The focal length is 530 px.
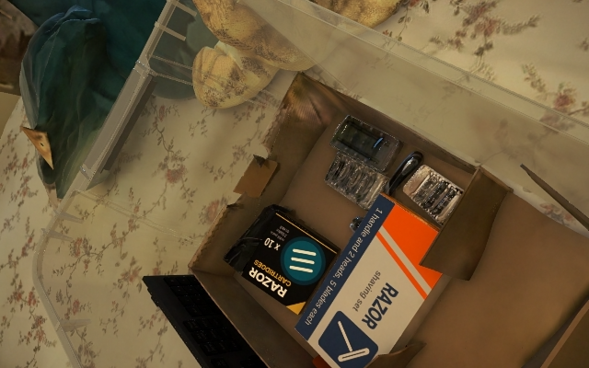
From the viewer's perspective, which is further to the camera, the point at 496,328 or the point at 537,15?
the point at 537,15

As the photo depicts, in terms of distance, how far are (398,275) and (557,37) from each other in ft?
0.992

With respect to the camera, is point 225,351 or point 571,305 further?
point 225,351

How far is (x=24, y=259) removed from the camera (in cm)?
105.7

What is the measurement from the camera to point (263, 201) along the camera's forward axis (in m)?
0.691

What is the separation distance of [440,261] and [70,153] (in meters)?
0.575

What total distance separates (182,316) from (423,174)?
321 millimetres

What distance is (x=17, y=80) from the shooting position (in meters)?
0.830

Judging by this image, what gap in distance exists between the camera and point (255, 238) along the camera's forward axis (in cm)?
65.1

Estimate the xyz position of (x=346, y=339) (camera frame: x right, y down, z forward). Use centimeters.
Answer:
(5.6, 16.8, 56.6)

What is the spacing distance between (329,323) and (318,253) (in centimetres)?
8.6

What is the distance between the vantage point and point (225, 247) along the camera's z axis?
27.03 inches

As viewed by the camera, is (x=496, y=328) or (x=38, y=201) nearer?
(x=496, y=328)

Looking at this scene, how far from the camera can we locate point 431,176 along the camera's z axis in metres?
0.576

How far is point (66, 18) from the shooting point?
0.711 meters

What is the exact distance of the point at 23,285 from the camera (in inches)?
40.70

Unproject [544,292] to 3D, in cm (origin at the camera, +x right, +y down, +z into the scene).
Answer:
(23.4, 10.1, 49.3)

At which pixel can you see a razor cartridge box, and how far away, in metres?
(296, 249), 0.642 metres
